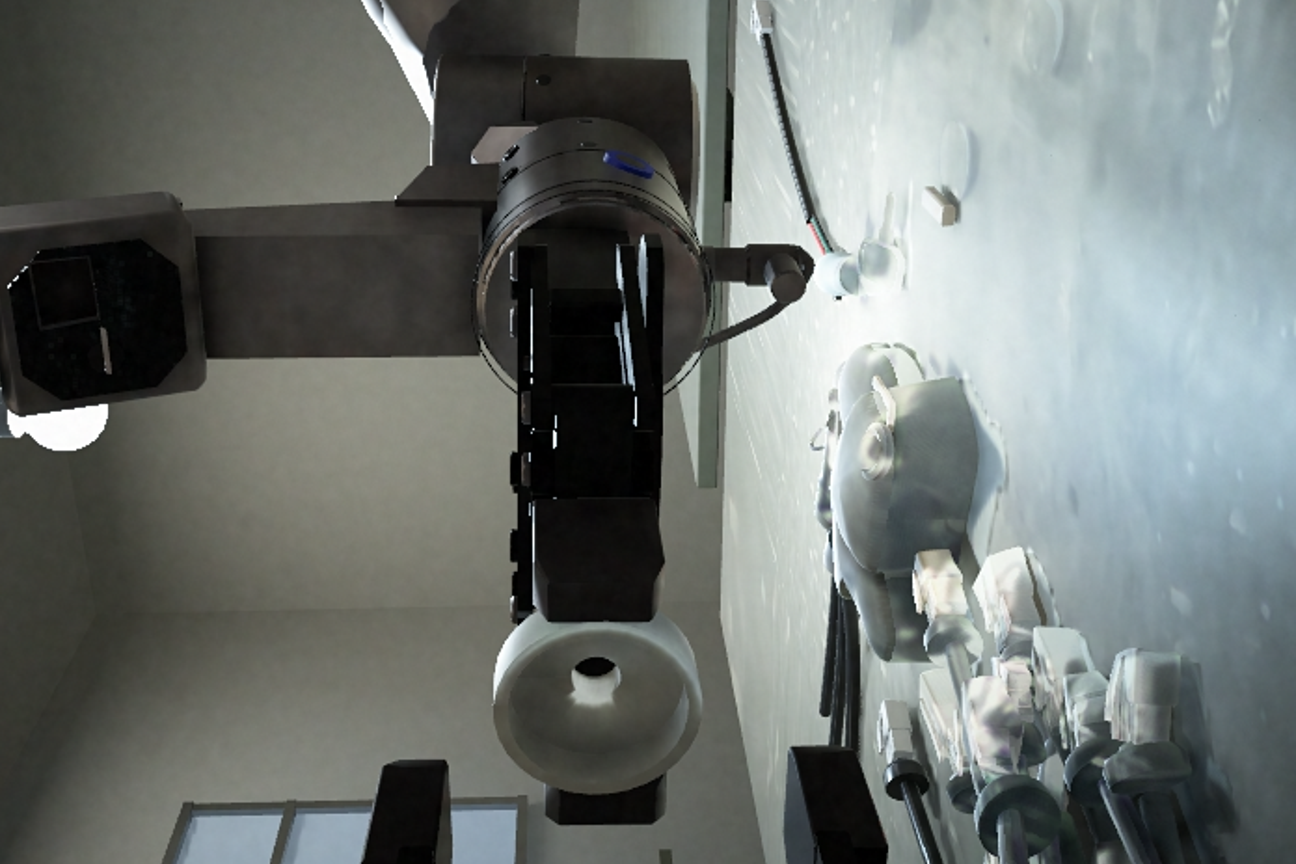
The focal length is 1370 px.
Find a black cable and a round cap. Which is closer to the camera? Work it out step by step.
Black cable: pixel (907, 777), depth ≈ 65.1 cm
Round cap: pixel (593, 715), depth ≈ 19.9 cm
Depths: 19.9 < 65.1
Answer: round cap
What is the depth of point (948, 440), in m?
0.57
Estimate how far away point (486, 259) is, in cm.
32.8
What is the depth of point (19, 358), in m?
0.31
